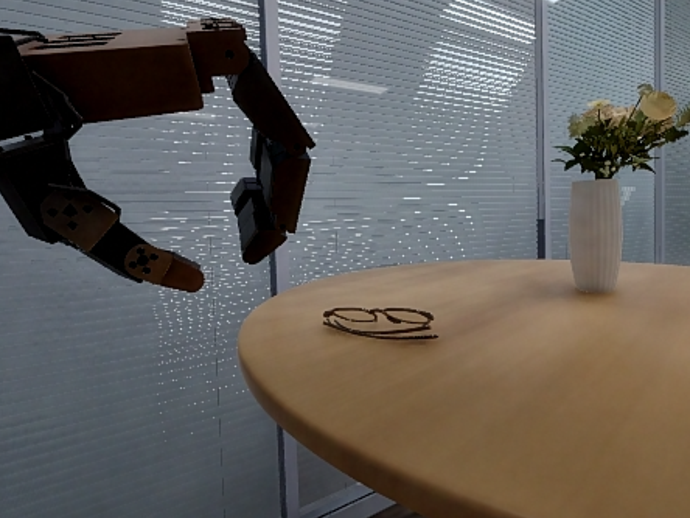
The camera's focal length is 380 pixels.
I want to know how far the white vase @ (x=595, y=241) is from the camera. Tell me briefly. The camera depth at the white vase @ (x=595, y=241) is 23.9 inches.
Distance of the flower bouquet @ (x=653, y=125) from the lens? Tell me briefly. The flower bouquet @ (x=653, y=125) sits 20.7 inches from the camera.
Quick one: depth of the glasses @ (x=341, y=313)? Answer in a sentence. Seen from the camera, the glasses @ (x=341, y=313) lie at a depth of 19.9 inches.
